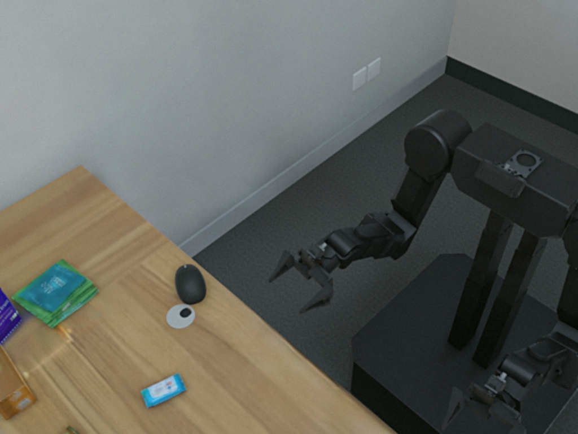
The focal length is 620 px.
From the viewpoint of this photo, the teal sachet at pixel (53, 281) is 1.54 m away.
From the viewpoint of this photo, the light blue packet at pixel (164, 391) is 1.35 m away.
From the viewpoint of this photo, pixel (109, 205) is 1.75 m away.
From the viewpoint of this photo, the grey cable hole cover at pixel (171, 320) is 1.49 m away.
From the viewpoint of this photo, the black computer mouse at pixel (189, 289) is 1.51 m away.
From the viewpoint of this photo, pixel (412, 362) is 1.94 m away.
From where the picture was taken, the green sachet at pixel (47, 316) is about 1.48 m away.
In this image, the depth of pixel (187, 248) is roughly 2.52 m.
